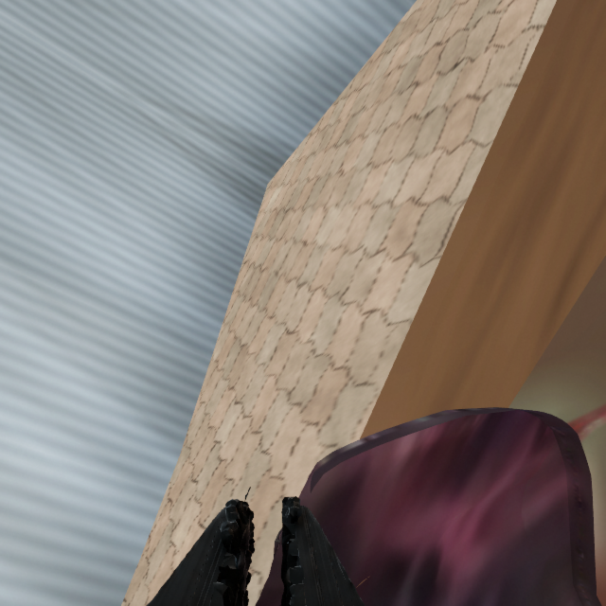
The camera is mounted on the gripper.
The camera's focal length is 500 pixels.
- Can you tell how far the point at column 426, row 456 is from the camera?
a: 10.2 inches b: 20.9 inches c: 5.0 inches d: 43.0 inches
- c
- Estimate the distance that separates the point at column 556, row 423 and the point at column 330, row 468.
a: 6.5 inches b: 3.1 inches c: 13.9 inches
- b
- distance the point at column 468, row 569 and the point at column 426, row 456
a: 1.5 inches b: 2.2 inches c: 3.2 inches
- b
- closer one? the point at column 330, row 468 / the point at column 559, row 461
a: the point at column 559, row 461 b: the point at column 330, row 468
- b
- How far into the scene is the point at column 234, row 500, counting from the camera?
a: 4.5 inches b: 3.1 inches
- b
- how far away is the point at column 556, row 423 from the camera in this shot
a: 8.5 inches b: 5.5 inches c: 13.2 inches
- b
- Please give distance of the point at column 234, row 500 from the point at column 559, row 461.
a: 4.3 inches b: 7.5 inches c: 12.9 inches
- a
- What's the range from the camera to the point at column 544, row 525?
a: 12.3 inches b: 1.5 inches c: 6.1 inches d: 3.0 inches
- c
